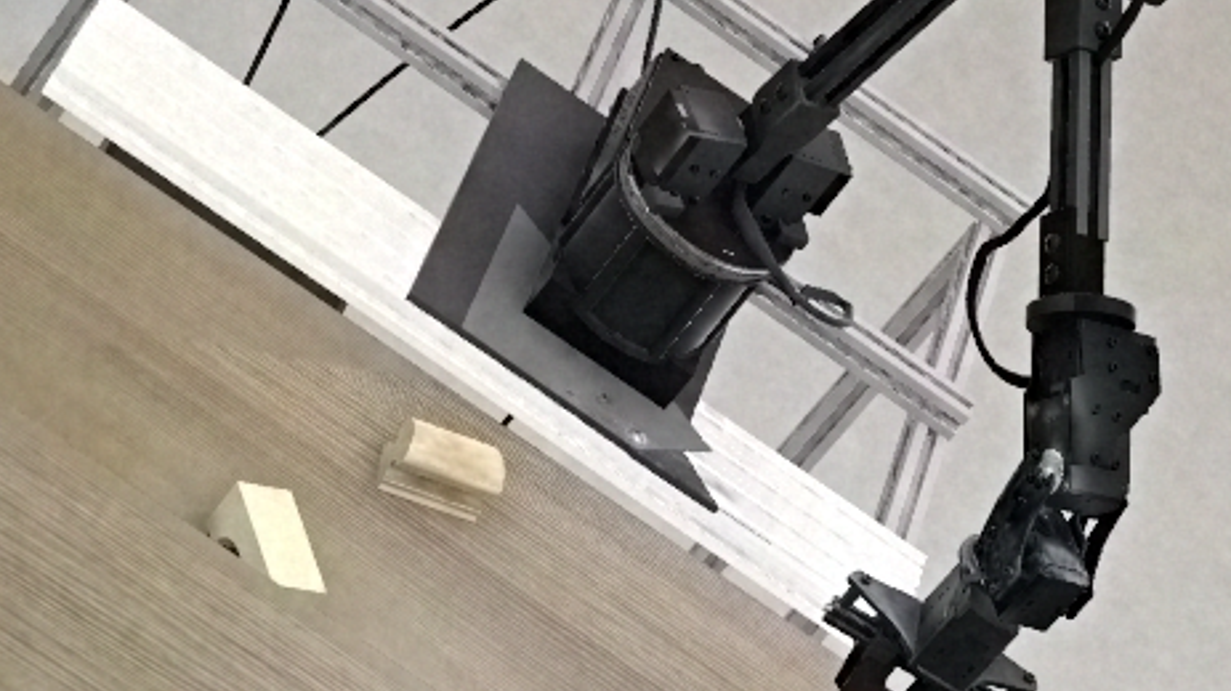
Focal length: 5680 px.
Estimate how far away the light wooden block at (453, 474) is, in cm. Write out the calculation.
Actual size ~ 5.9 cm
Opposite edges: (383, 450), (502, 491)
Size in the image = sqrt((502 - 383)**2 + (491 - 450)**2) = 126 px
Distance = focal length * actual size / size in the image = 5680 * 5.9 / 126 = 266.0 cm
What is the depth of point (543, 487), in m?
2.73
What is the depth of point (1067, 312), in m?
2.51
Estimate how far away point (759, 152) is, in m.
2.74
